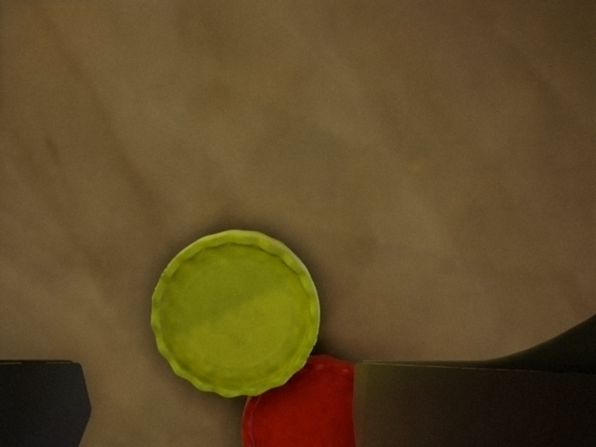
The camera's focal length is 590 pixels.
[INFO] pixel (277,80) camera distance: 0.121 m.
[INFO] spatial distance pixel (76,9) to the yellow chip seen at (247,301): 0.068 m.
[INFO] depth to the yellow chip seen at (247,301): 0.113 m.
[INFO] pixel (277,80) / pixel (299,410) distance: 0.071 m.
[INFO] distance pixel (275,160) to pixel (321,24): 0.029 m.
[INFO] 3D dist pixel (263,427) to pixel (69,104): 0.080 m.
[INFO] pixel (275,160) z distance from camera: 0.124 m.
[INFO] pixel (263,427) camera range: 0.129 m.
